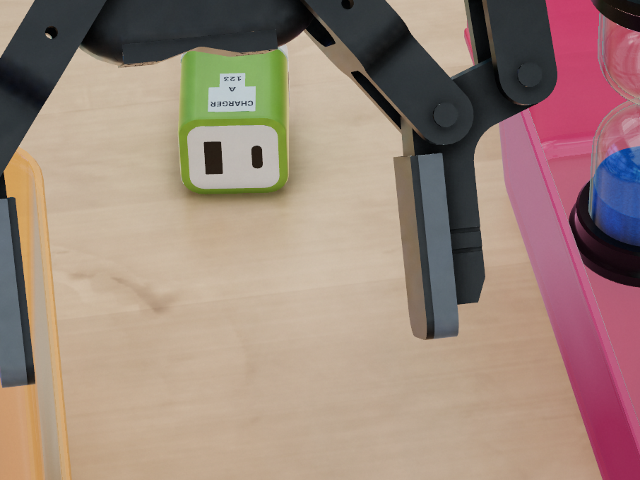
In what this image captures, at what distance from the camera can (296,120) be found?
90.1 centimetres

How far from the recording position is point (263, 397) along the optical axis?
810mm

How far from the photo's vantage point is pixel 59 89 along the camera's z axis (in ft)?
3.000

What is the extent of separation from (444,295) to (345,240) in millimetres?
272

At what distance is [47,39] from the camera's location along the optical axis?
0.570 m

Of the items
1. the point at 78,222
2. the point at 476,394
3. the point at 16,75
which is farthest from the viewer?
the point at 78,222

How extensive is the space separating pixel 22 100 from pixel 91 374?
253 mm

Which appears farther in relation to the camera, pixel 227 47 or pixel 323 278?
pixel 323 278

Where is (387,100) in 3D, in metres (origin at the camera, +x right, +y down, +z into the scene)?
(0.014, -0.028, 0.588)

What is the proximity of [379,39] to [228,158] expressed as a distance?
11.38 inches

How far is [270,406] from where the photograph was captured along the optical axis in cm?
80.8

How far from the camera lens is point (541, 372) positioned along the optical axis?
81.5cm

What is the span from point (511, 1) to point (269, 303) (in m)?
0.266

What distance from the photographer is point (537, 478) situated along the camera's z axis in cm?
78.5

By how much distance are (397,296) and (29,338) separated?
275 mm

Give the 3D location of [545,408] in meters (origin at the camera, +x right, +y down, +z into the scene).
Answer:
(0.063, 0.047, 0.805)

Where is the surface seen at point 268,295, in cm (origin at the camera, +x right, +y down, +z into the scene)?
(-1.5, 1.6, 84.1)

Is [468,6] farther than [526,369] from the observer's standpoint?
No

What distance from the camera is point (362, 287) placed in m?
0.843

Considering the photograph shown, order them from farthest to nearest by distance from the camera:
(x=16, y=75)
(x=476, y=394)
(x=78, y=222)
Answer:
(x=78, y=222), (x=476, y=394), (x=16, y=75)

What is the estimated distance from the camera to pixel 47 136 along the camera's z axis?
897 mm

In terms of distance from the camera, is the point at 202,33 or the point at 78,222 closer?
the point at 202,33

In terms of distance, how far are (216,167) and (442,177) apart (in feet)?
0.937
